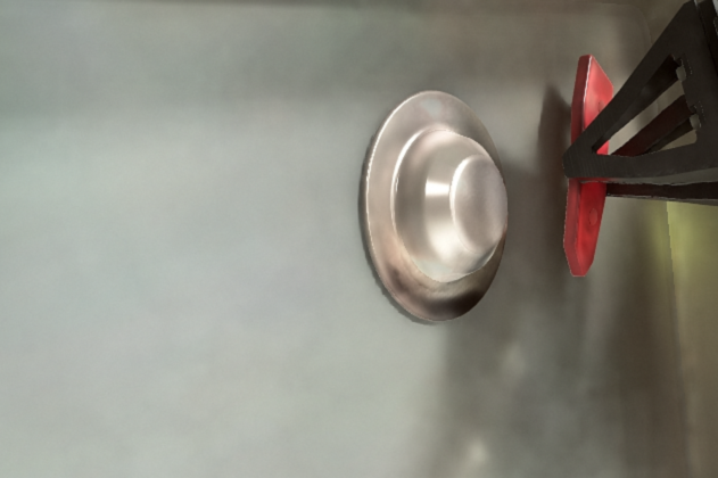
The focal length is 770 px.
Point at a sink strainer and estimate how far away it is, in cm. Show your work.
Pixel: (436, 146)
Edge pixels: (434, 90), (434, 322)
Size in pixels = 322 - 90 = 232 px
True size ≈ 8.6 cm
Distance = focal length * true size / size in pixels = 770 * 8.6 / 232 = 28.5 cm
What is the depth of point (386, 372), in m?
0.27
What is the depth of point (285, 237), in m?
0.23
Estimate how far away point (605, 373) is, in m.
0.40
